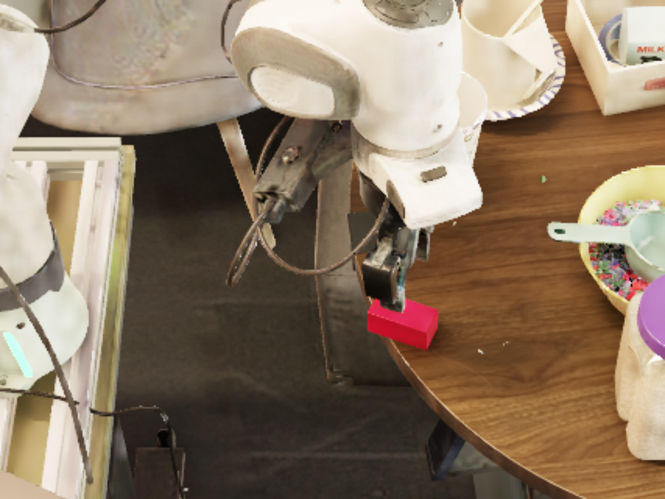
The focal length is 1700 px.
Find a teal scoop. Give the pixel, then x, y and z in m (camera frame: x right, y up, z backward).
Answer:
[645, 244], at (0.298, 0.005, -1.614)

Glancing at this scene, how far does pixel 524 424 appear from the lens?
1.524 meters

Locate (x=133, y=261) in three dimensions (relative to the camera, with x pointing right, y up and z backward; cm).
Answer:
(-34.8, -2.0, -296.6)

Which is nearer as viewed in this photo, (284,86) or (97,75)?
(284,86)

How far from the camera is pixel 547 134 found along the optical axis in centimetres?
174.2

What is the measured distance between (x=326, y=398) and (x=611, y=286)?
49.13 inches

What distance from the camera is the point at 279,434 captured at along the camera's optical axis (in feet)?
8.966

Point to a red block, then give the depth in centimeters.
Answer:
[421,326], 155.9 centimeters

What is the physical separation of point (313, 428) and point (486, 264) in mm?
1146

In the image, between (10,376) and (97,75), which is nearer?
(10,376)

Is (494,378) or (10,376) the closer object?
(494,378)

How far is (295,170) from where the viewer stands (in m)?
1.383

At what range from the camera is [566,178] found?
1.704m

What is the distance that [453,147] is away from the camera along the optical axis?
53.26 inches

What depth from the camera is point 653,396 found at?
1416 millimetres

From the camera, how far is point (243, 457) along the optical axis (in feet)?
8.886

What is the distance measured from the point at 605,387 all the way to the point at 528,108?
32.2cm

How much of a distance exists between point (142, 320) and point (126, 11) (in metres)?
0.520

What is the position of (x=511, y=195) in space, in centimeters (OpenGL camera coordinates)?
(17.9, 5.4, -169.3)
